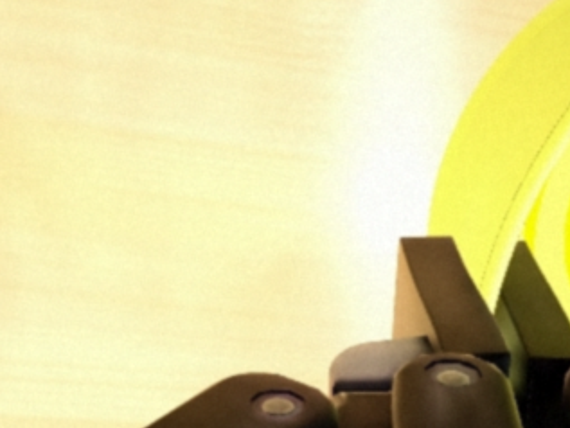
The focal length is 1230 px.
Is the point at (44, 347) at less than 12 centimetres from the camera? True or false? False
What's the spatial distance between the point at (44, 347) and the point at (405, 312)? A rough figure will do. Around 16 centimetres
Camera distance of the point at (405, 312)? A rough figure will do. Around 16 centimetres
